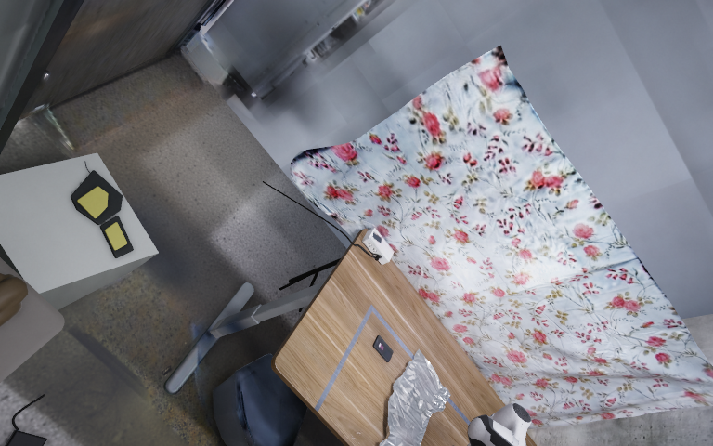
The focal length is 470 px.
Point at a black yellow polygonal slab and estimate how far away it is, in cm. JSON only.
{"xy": [96, 203], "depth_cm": 179.7}
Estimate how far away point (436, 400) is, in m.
1.929
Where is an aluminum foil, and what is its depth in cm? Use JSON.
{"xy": [430, 397], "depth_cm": 191.7}
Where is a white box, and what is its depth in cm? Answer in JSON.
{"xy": [70, 255], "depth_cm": 169.4}
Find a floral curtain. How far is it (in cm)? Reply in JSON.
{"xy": [577, 282], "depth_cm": 177.7}
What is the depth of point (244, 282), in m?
2.511
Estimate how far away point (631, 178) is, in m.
2.159
